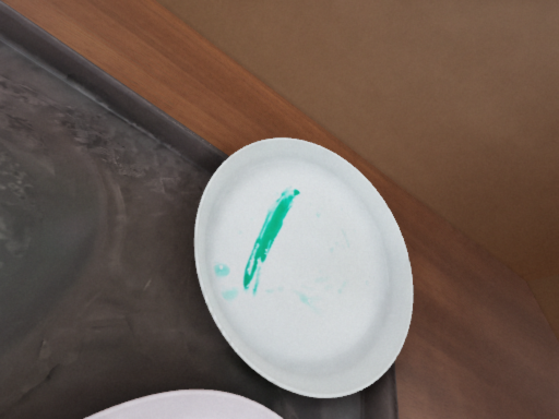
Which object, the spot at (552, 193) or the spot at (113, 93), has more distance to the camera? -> the spot at (552, 193)
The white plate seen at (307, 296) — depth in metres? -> 0.168 metres
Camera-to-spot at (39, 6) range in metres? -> 0.196 metres
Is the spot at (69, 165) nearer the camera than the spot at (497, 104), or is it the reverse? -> the spot at (69, 165)
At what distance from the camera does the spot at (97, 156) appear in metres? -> 0.153 metres
